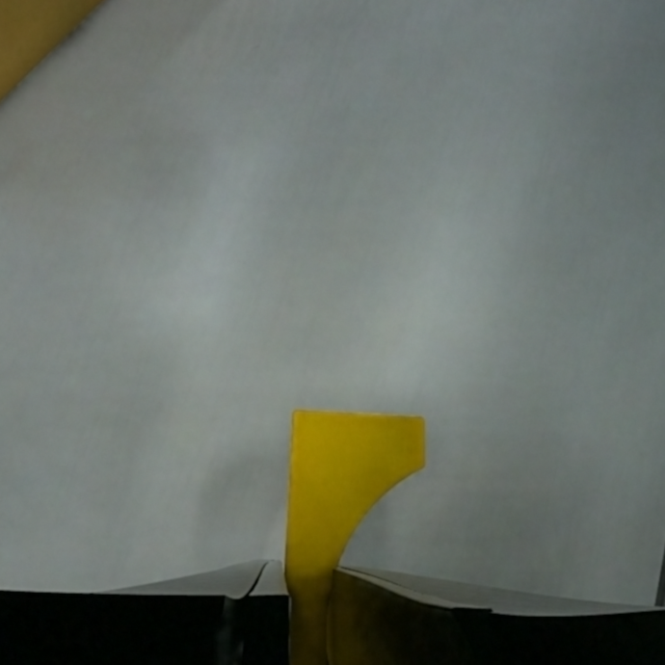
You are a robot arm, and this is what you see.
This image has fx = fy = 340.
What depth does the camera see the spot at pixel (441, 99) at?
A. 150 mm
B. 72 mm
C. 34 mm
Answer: A
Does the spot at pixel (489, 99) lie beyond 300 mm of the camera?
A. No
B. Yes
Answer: A
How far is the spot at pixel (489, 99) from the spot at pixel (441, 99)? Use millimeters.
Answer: 18 mm
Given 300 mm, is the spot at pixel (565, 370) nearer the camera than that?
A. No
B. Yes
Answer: B
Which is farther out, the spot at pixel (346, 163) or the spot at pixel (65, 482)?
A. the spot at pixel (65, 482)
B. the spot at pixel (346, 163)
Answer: B
